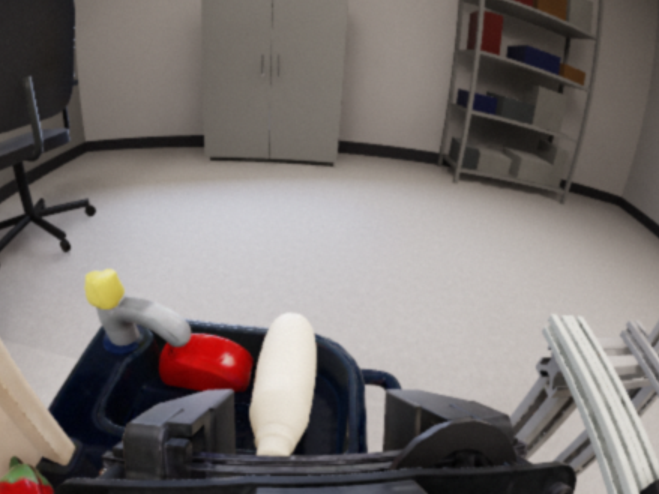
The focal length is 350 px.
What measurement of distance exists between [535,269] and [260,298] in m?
1.225

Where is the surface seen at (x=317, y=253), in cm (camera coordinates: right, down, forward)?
(-4.6, 2.3, 136.3)

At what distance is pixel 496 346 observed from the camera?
39.10 inches

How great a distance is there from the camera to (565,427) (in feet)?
2.380

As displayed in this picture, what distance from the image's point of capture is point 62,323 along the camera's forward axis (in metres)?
0.855

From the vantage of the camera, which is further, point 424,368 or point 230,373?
point 424,368

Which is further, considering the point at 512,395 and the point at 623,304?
the point at 623,304

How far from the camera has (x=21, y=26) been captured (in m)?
0.730

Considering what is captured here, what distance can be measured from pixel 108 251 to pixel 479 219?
184.1 cm

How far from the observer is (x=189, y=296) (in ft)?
3.460

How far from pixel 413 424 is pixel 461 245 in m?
1.586

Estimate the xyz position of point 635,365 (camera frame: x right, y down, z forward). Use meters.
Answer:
(0.295, 0.101, 0.234)

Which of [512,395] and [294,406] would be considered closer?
[294,406]

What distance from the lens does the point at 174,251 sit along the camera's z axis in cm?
127.8

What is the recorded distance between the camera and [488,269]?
1394 millimetres

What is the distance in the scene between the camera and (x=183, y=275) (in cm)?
114.9

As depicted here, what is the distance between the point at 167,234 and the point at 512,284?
57.11 inches
